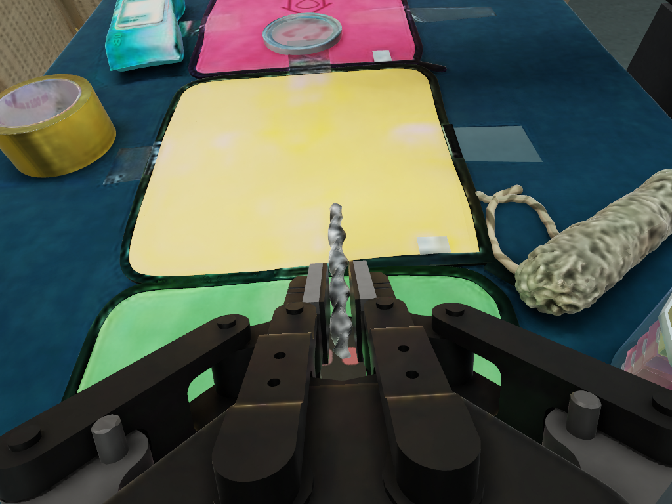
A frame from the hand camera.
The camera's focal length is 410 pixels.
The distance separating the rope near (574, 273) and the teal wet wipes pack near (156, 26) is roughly 0.527 m.
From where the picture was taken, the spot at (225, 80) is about 0.486 m away.
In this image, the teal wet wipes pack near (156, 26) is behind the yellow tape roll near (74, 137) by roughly 0.117 m.
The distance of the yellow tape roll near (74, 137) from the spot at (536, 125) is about 0.445 m.
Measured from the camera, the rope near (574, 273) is 0.250 m away.
